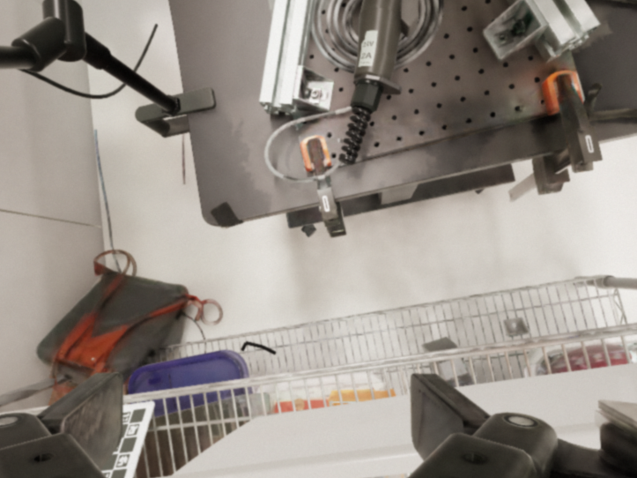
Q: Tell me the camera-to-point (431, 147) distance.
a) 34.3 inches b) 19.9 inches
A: b) 19.9 inches
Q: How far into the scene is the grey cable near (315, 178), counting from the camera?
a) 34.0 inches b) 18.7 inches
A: b) 18.7 inches
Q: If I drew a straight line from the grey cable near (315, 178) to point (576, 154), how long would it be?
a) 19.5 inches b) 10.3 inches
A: b) 10.3 inches
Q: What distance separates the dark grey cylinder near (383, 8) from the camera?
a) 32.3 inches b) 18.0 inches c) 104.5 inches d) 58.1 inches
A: b) 18.0 inches
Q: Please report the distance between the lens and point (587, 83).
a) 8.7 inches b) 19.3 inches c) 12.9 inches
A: b) 19.3 inches
